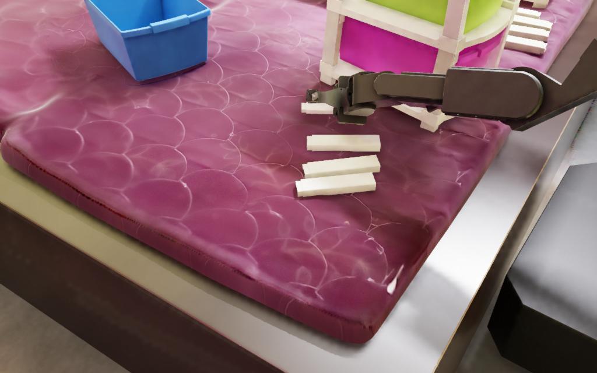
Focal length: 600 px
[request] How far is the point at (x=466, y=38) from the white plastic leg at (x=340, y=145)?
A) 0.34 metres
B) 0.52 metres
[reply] A)
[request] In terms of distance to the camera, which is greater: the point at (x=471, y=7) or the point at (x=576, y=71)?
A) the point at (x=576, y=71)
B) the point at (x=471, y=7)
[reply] B)
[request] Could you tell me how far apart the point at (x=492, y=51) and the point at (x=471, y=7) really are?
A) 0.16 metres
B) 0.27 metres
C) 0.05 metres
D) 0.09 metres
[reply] B)
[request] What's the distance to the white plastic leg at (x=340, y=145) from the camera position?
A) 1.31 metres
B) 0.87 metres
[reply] A)
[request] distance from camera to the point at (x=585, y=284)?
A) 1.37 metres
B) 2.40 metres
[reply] A)
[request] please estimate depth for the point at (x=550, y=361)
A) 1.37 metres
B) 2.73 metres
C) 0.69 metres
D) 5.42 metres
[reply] A)
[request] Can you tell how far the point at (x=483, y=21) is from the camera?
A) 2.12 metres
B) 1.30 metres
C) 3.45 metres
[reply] B)
